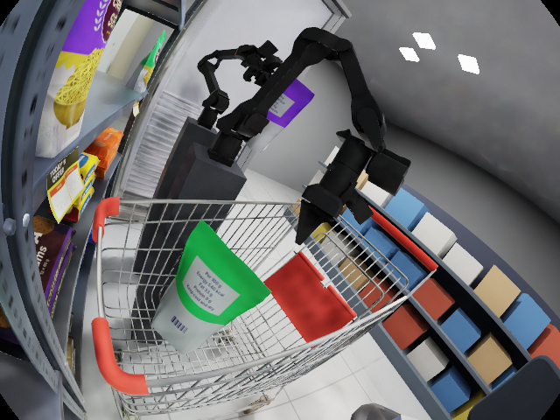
| viewer distance to the price tag at pixel (58, 184) | 0.19 m |
| viewer distance to the green snack bag at pixel (213, 298) | 0.42 m |
| viewer distance to the wire shopping cart at pixel (293, 287) | 0.66 m |
| viewer distance to pixel (251, 239) | 2.17 m |
| viewer distance to pixel (274, 13) | 1.07 m |
| viewer distance to pixel (324, 12) | 1.21 m |
| pixel (395, 353) vs pixel (476, 367) nearer camera | pixel (476, 367) |
| depth reading for pixel (325, 404) | 0.95 m |
